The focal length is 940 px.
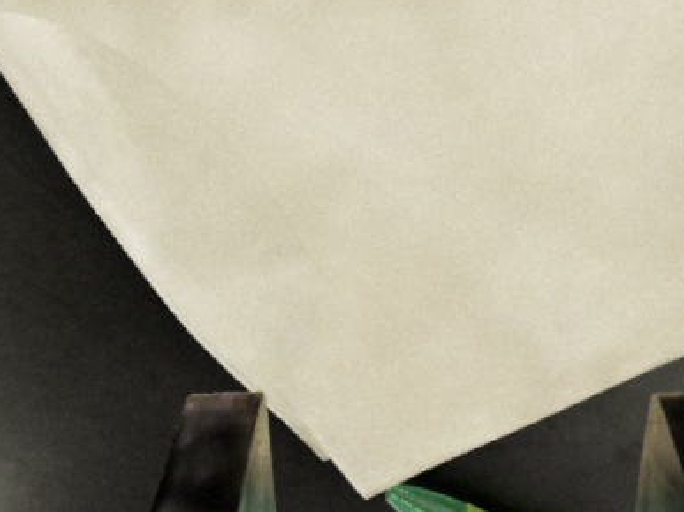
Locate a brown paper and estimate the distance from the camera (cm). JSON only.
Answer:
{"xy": [591, 76], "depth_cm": 15.2}

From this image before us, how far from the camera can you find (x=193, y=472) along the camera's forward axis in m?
0.086

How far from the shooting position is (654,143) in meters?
0.158

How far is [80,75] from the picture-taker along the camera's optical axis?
6.11 inches

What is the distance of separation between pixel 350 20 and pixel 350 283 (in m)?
0.051

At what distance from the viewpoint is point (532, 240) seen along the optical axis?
17.0cm

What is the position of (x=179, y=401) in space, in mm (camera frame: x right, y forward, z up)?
(-33, 204, -29)

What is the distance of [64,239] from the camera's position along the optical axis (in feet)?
0.600

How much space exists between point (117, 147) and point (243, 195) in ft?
0.074

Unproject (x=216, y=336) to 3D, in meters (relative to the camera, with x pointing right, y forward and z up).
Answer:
(-0.022, 0.177, -0.014)

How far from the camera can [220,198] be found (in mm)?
166

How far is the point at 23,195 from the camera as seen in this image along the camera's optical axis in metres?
0.178

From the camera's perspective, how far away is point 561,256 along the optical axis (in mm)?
172
